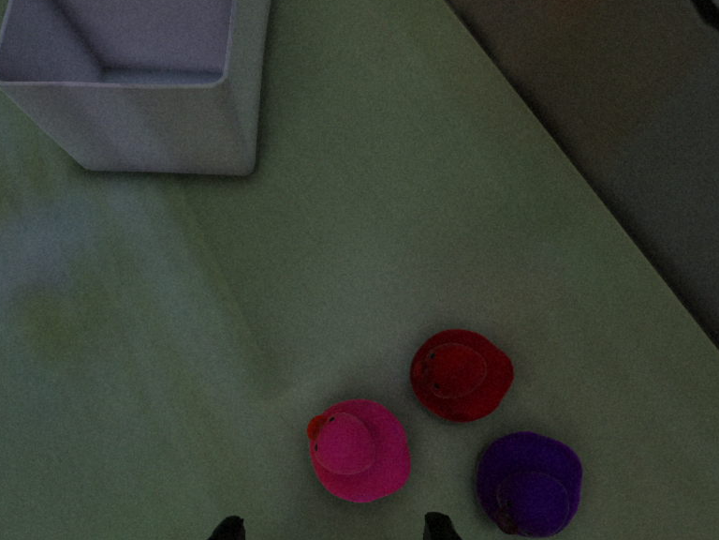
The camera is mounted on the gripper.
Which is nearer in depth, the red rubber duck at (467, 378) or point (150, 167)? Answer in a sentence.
The red rubber duck at (467, 378) is the nearer one.

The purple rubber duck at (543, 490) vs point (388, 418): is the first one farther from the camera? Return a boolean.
False

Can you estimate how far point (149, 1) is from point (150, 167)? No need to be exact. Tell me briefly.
approx 0.09 meters

